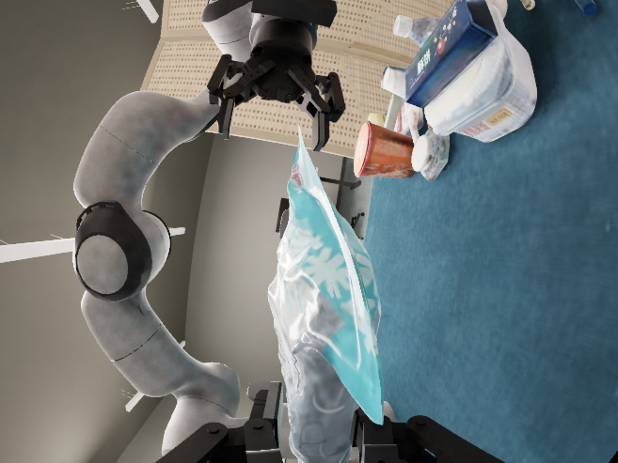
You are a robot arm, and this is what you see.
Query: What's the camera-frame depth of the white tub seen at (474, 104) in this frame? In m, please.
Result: 0.225 metres
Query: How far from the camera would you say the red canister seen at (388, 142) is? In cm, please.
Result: 48.7 centimetres
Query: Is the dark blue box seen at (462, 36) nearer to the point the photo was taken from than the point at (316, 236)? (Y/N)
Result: N
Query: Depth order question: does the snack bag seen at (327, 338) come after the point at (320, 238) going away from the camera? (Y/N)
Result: N
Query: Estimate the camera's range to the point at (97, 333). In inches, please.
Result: 11.1 inches
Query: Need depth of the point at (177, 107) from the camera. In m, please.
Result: 0.313 metres
